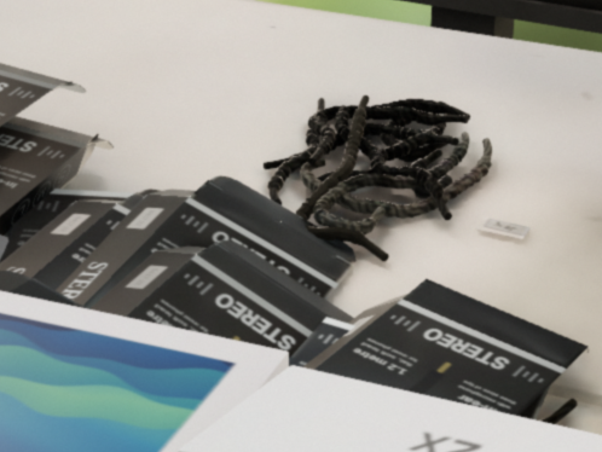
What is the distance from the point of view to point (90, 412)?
432mm

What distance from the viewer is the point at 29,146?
79.5cm

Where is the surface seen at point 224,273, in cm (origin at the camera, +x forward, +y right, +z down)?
(72.3, -3.0, 1.9)

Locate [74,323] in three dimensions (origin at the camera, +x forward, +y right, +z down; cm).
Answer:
(47.2, -5.8, 2.5)

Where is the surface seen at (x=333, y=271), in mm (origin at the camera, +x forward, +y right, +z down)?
(769, 13, 19)

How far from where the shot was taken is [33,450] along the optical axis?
1.366 ft

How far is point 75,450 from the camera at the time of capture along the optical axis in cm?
41.6

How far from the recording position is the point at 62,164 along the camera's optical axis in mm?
783

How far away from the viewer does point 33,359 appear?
45.5 cm

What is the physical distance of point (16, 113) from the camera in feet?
2.621

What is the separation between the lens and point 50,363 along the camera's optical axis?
0.453 meters

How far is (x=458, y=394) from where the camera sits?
0.651m
